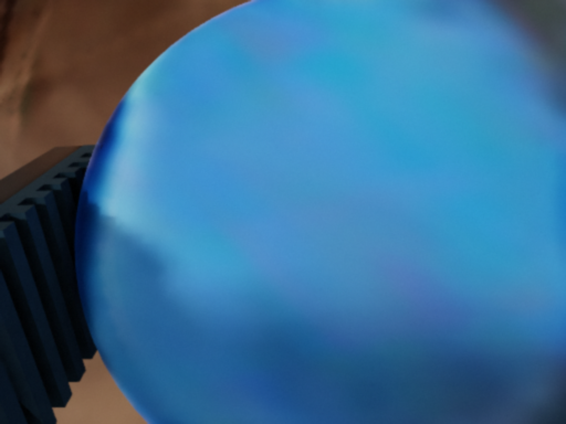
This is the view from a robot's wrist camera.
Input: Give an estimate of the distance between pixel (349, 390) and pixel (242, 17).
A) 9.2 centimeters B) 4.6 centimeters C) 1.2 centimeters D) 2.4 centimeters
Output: B
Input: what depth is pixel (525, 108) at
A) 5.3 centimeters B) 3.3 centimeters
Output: A
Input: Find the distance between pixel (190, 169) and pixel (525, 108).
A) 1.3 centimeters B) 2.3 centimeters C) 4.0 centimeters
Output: C
